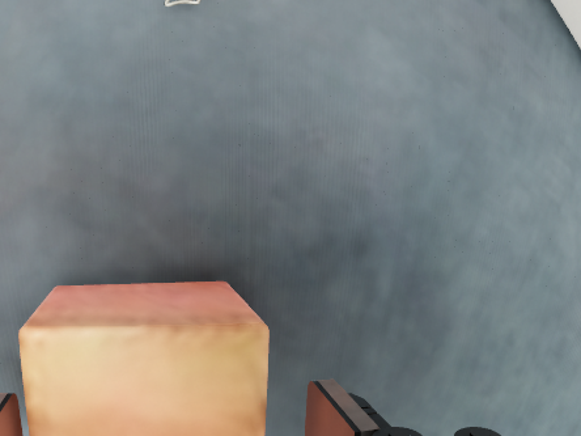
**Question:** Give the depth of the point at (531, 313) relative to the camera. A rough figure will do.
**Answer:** 25 cm

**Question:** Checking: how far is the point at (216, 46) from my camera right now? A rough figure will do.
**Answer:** 19 cm

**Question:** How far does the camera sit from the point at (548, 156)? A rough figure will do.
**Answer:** 25 cm

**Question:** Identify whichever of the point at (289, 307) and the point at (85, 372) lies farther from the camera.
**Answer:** the point at (289, 307)

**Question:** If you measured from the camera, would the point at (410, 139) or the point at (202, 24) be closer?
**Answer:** the point at (202, 24)

